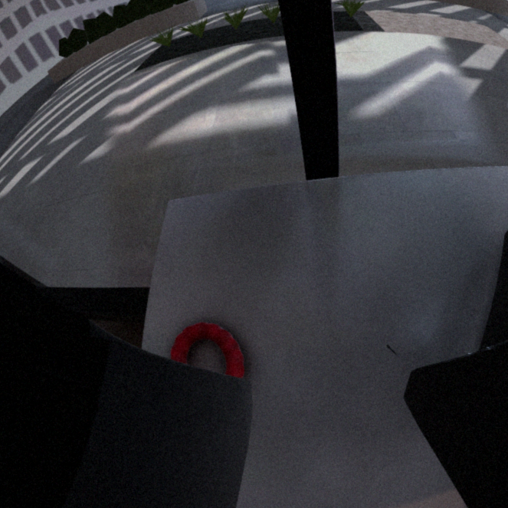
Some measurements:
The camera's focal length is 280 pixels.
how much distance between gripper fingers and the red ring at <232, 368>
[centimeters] 18.1 cm
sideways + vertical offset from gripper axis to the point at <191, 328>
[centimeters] left by 10.2 cm, down by 7.8 cm
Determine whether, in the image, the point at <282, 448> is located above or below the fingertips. below
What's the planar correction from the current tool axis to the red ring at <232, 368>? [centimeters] left by 5.8 cm, down by 10.1 cm
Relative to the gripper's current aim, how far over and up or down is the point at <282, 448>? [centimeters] left by 1.3 cm, down by 16.4 cm
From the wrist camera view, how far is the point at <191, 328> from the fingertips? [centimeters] 21.3 cm
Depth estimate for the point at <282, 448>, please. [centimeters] 19.1 cm
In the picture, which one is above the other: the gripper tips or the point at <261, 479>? the gripper tips
